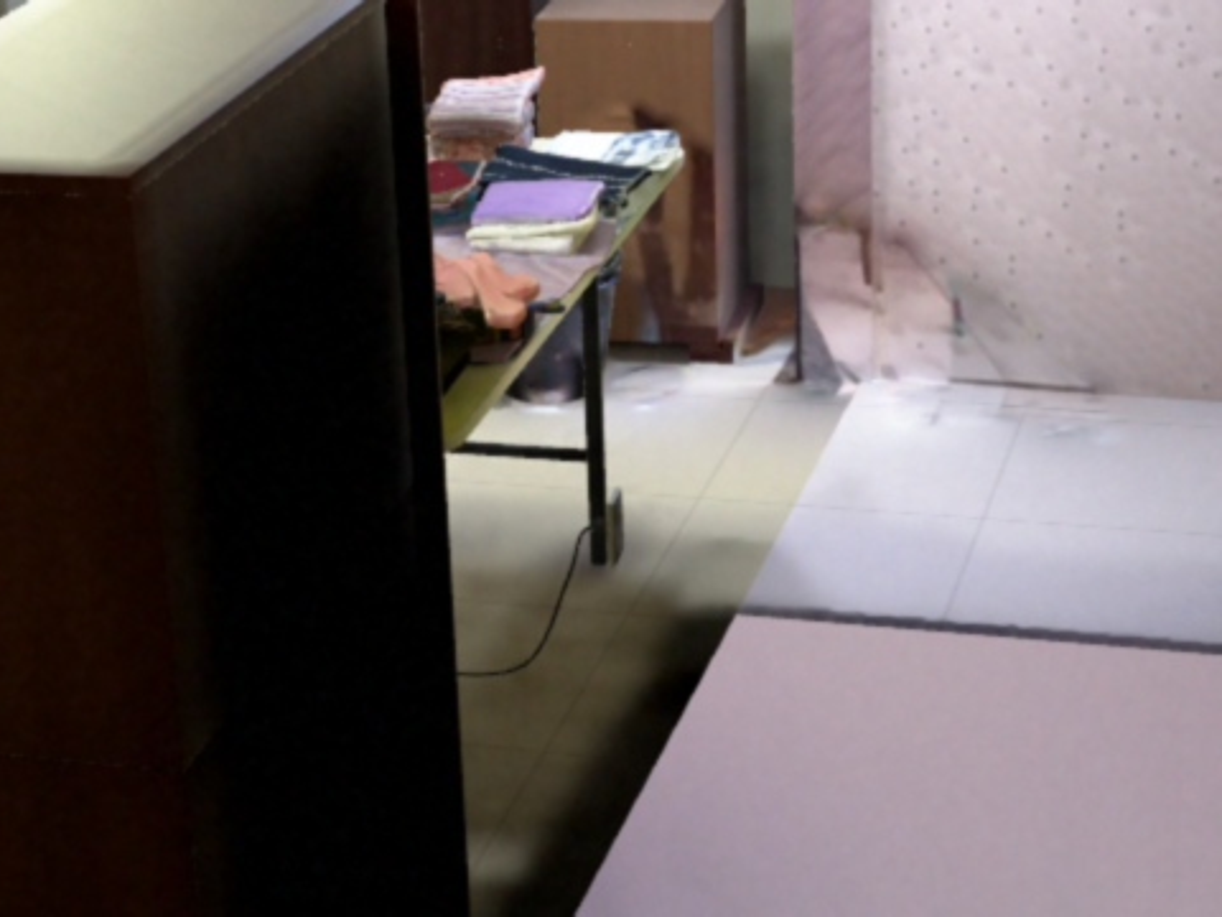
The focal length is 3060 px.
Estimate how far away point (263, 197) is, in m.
3.514
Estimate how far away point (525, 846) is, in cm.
458.2
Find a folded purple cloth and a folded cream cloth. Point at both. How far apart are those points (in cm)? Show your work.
Folded purple cloth: pixel (574, 199), depth: about 490.6 cm
Folded cream cloth: pixel (543, 238), depth: about 485.9 cm
Offset in the image plane: about 8.2 cm
Depth offset = 490.6 - 485.9 = 4.7 cm
Straight-line distance = sqrt(offset in the image plane^2 + depth offset^2) = sqrt(8.2^2 + 4.7^2) = 9.5 cm
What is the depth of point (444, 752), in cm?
428.0
